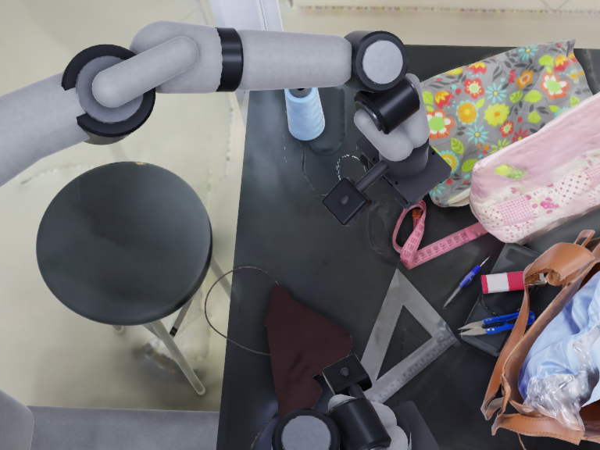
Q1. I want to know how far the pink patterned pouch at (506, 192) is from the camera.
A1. 1.37 metres

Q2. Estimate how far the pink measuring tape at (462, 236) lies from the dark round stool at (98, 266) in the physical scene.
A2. 0.67 metres

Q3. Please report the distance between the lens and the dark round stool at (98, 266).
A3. 1.83 metres

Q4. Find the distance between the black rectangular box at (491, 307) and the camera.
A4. 1.38 metres

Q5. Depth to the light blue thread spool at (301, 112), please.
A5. 1.44 metres

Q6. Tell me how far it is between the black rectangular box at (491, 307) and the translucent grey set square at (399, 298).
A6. 0.12 metres

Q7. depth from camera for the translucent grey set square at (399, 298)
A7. 1.42 metres

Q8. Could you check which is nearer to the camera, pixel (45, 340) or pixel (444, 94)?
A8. pixel (444, 94)

